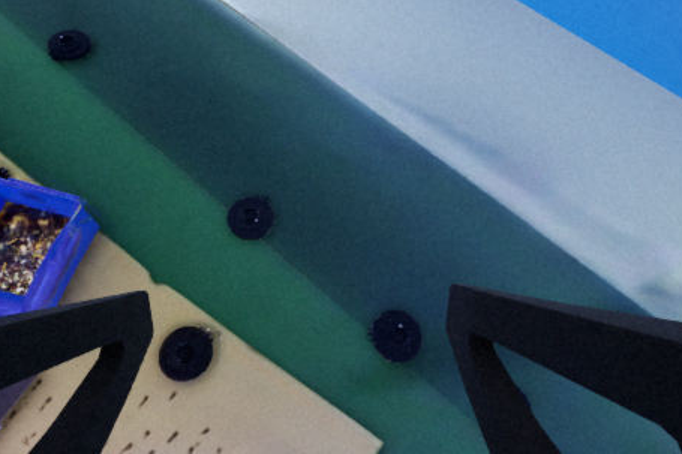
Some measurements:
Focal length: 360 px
Before grasping the black disc located at (x=195, y=348), what lateral and vertical alignment move is needed?
(A) right by 0.116 m / up by 0.172 m (B) left by 0.116 m / up by 0.172 m (C) left by 0.116 m / down by 0.172 m (D) right by 0.116 m / down by 0.172 m
C
sideways and vertical correction to aim the gripper at the spot at pixel (x=296, y=120)?
(A) right by 0.026 m / down by 0.038 m (B) right by 0.026 m / up by 0.038 m (C) left by 0.026 m / up by 0.038 m (D) left by 0.026 m / down by 0.038 m
C
Relative to the claw's center line in the wrist camera, how far up or down is the spot at pixel (x=236, y=388)?
(A) down by 0.208 m (B) up by 0.208 m
A
How far forward of the tool tip is the black disc located at (x=195, y=348), along the tool axis?
(A) 0.402 m (B) 0.211 m
B
Give the along-axis distance from the fingertip plane to the spot at pixel (x=296, y=120).
(A) 0.859 m (B) 0.207 m (C) 1.749 m (D) 0.422 m
D
Compute the lateral displacement of the spot at pixel (x=236, y=388) from the center of the fingertips.
(A) right by 0.075 m (B) left by 0.075 m
B
How far is the spot at pixel (x=236, y=388) from me, looking through this camera?
(A) 0.347 m (B) 0.648 m
A
